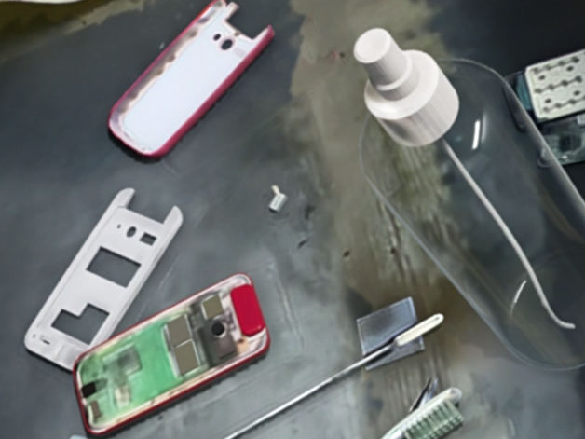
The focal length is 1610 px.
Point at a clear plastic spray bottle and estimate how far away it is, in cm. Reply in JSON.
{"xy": [546, 297], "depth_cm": 69.9}
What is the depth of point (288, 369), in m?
0.82
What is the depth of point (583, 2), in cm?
86.0
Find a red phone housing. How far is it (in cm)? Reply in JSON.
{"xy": [186, 335], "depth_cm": 84.1}
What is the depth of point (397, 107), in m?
0.61
